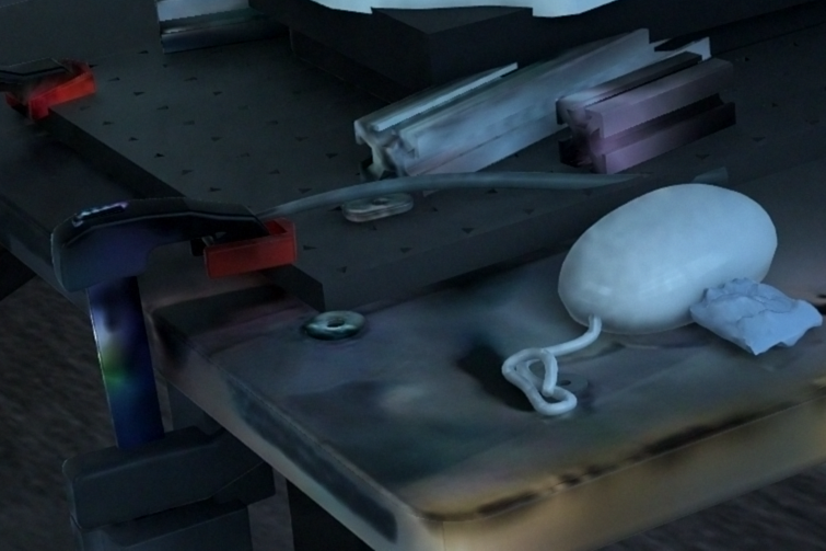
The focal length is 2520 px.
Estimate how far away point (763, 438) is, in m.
0.763
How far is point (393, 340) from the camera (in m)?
0.842
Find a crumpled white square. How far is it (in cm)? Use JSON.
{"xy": [782, 317], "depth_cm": 80.0}
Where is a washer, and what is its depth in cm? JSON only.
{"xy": [326, 319], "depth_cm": 85.7}
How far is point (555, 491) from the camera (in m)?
0.733
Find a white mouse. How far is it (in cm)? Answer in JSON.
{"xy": [614, 286], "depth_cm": 81.7}
